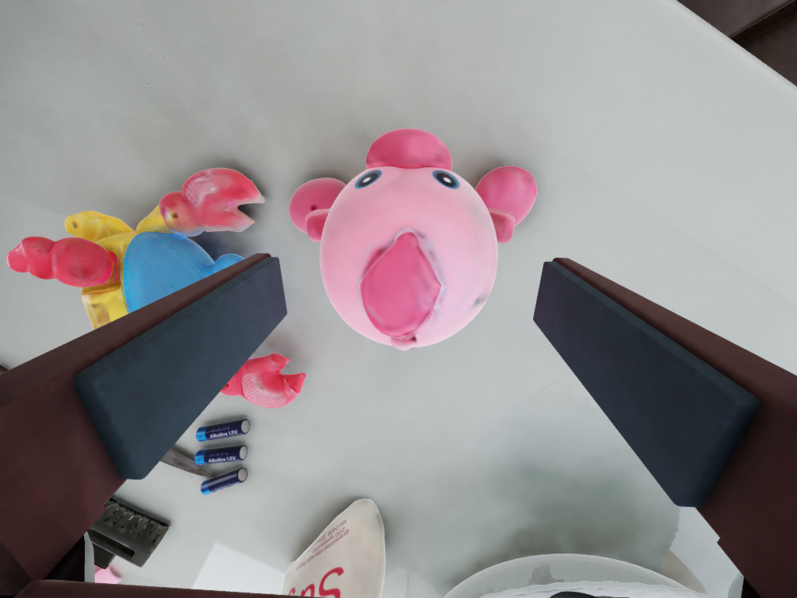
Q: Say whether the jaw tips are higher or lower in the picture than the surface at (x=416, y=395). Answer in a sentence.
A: In the picture, the jaw tips appear higher than the surface at (x=416, y=395).
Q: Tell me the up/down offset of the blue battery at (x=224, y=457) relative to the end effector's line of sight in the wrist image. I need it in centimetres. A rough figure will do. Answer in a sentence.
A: That's 22 cm down, gripper frame.
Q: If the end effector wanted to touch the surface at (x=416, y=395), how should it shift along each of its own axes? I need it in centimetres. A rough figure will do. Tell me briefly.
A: Estimate: 1 cm right, 15 cm down and 12 cm forward.
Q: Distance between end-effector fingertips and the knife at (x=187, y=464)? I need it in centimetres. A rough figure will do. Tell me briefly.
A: Looks like 35 cm.
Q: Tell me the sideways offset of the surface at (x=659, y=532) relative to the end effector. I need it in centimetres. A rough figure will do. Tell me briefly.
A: Estimate: 25 cm right.
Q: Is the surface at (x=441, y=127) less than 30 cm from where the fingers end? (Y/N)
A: Y
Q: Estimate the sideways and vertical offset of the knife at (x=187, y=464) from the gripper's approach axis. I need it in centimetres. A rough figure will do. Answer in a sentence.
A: In the gripper's own frame, pointing the fingers straight at the knife at (x=187, y=464) calls for a shift of 23 cm left and 25 cm down.
